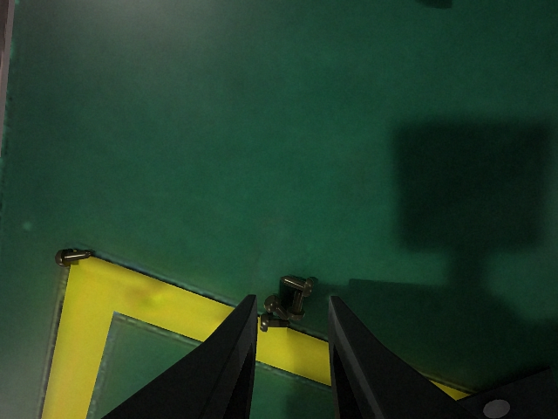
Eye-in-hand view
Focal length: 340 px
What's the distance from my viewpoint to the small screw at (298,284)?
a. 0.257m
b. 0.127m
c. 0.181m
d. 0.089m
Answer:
b
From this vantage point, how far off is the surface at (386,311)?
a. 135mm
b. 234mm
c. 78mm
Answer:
a
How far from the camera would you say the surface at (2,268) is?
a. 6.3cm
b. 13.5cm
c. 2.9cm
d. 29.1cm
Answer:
b
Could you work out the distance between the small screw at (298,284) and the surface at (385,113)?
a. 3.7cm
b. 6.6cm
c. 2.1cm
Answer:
b
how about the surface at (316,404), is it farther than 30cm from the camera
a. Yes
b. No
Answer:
b
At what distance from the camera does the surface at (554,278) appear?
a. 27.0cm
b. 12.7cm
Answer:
b
